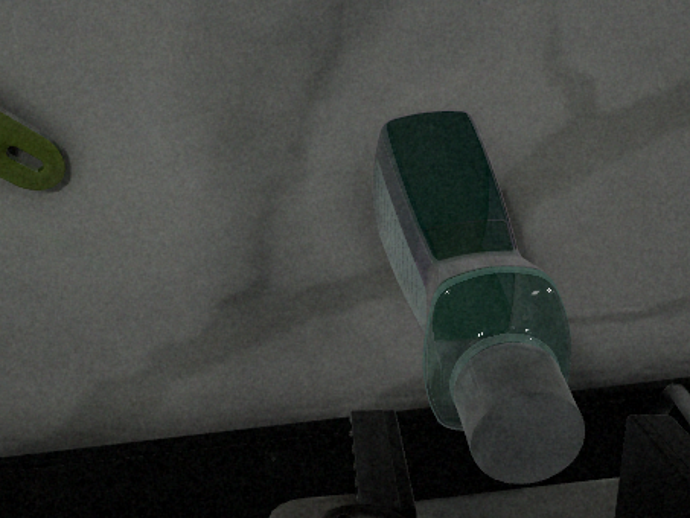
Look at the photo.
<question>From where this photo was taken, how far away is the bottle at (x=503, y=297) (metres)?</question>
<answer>0.221</answer>
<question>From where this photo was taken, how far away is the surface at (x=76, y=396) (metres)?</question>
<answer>0.342</answer>
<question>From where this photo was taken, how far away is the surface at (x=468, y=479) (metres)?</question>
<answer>0.365</answer>
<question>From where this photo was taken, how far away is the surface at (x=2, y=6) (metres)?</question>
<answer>0.280</answer>
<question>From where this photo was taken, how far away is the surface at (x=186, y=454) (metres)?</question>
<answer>0.350</answer>
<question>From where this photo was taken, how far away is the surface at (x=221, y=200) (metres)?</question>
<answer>0.313</answer>
